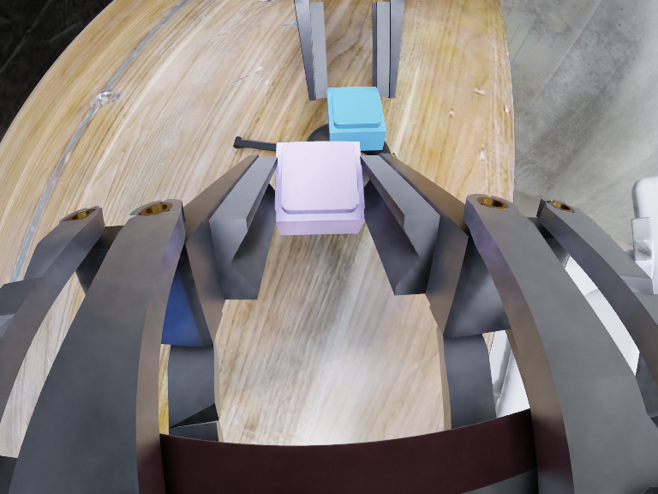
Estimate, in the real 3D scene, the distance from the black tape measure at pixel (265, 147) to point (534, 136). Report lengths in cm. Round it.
~104 cm
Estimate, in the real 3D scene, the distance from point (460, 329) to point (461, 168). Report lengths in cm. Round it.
~22 cm
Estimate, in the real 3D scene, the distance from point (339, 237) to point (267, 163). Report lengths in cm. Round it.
~13 cm
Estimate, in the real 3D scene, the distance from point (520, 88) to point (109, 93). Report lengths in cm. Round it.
~100 cm
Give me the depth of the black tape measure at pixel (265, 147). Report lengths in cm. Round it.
~23 cm
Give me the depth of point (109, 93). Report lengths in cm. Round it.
~27 cm
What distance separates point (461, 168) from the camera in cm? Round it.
~24 cm
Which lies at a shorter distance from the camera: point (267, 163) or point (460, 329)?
point (460, 329)
